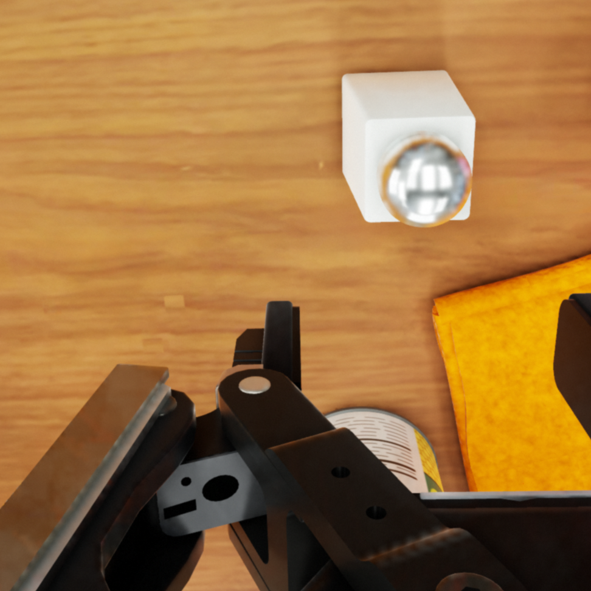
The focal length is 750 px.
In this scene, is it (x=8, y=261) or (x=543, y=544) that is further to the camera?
(x=8, y=261)

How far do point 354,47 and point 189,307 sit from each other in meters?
0.114

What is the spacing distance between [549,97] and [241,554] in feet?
0.627

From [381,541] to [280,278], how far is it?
0.198m

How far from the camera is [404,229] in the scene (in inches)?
10.75

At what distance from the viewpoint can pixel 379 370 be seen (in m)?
0.298

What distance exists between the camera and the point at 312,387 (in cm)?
30.2

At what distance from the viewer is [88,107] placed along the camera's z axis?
0.837 ft

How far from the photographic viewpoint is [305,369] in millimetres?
298

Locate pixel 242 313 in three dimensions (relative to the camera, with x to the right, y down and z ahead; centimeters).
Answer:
(-2.0, 0.7, 28.8)

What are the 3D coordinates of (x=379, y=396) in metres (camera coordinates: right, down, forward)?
(0.033, 0.040, 0.303)

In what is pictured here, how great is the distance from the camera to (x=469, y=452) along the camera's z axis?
0.300 m

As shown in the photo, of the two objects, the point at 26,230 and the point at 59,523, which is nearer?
the point at 59,523

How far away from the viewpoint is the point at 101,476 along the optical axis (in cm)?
10.3

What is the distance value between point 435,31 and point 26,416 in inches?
8.60

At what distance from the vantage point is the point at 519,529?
3.86 inches

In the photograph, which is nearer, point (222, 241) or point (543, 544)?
point (543, 544)
